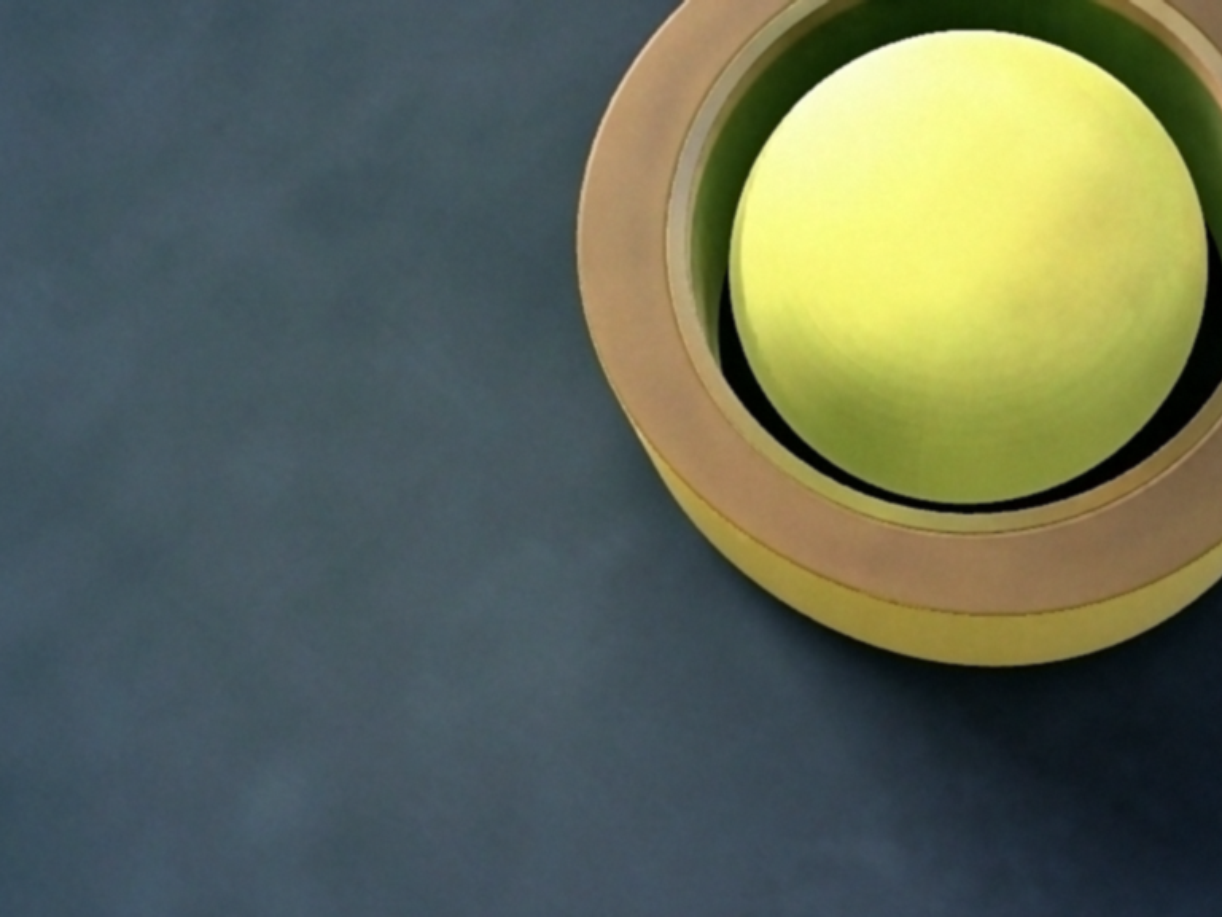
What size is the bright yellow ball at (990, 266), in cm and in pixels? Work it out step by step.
True size: about 6.3 cm
Endpoints: (728, 266), (1207, 266)
Apparent size = 1207 - 728 = 479 px
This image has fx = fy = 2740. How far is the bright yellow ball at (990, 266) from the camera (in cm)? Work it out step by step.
Depth = focal length * true size / apparent size = 2740 * 6.3 / 479 = 36.0 cm
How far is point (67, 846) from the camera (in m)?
0.417
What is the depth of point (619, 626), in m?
0.409
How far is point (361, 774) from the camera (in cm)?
41.1
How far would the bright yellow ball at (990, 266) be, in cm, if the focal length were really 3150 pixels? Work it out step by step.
Depth = focal length * true size / apparent size = 3150 * 6.3 / 479 = 41.4 cm
